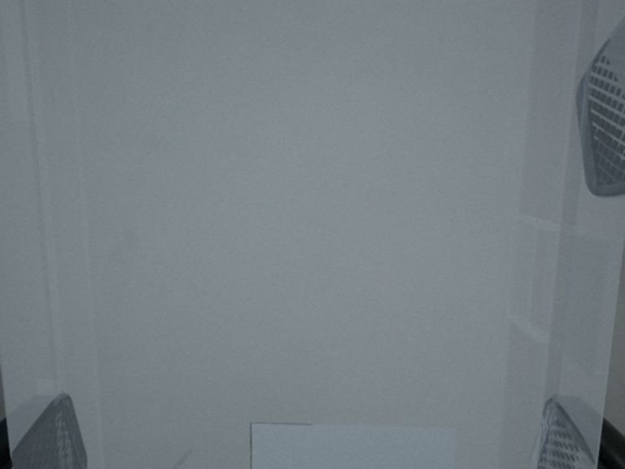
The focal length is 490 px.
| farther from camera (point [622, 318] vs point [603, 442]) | point [622, 318] |
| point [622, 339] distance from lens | 15.9 cm |
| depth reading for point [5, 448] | 7.6 cm |
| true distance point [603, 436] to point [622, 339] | 9.7 cm |
